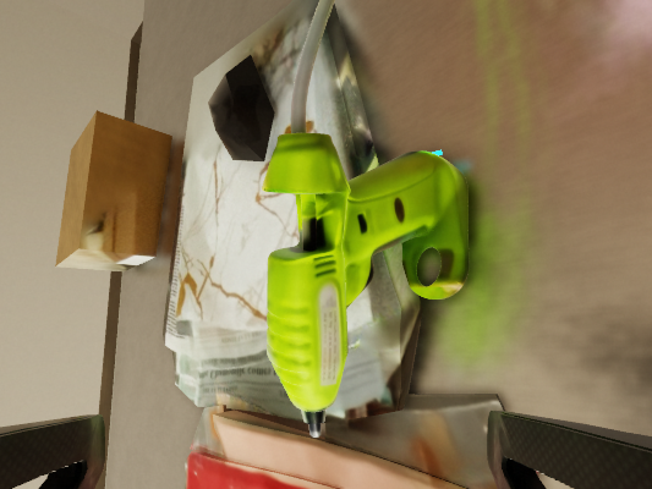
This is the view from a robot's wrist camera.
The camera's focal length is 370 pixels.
The black faceted block near x=246, y=105 or the brown box near x=135, y=185: which one is nearer the camera?
black faceted block
Guess how far the spot at pixel x=466, y=478 is from the lens. I need it in cm.
22.4
Checking: how far is the green glue gun near x=396, y=194 from my camera right now? I need it in cm.
21.6
Now determine: the spot at pixel x=168, y=355 or the spot at pixel x=323, y=401, which is farther from the camera?
spot at pixel x=168, y=355
More than 50 cm between the camera and the spot at pixel x=560, y=251?
No.
Find the depth of the spot at pixel x=475, y=251. I need it in cm.
24.2
